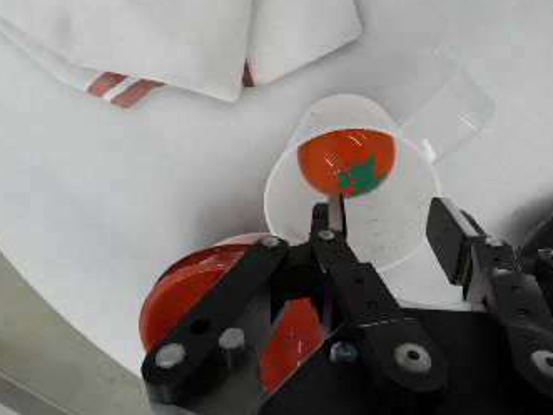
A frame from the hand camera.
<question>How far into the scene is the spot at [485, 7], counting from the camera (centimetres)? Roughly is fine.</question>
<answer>about 18 centimeters</answer>
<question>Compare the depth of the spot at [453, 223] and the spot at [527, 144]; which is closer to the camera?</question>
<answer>the spot at [453, 223]</answer>
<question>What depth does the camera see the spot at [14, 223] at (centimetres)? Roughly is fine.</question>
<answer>about 32 centimeters</answer>
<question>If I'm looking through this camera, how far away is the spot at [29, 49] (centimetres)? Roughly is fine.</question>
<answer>about 24 centimeters</answer>
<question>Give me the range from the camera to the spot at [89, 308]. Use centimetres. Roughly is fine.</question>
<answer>about 37 centimeters</answer>
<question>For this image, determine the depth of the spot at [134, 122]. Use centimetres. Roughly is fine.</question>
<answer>about 26 centimeters</answer>
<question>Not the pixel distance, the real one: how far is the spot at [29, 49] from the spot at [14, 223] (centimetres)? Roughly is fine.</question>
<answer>about 15 centimeters</answer>
